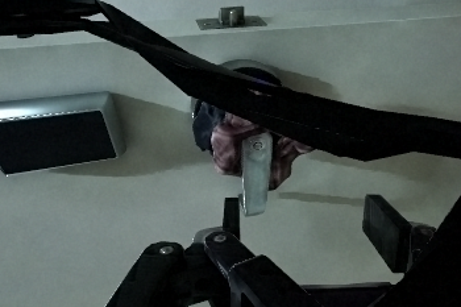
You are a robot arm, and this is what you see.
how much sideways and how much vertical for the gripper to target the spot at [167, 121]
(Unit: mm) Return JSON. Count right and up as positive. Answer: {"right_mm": -98, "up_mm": 22}
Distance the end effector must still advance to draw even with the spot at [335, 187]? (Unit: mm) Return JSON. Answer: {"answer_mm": 233}
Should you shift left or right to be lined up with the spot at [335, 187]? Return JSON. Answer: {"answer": "right"}
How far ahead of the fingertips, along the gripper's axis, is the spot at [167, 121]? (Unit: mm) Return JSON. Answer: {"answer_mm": 141}
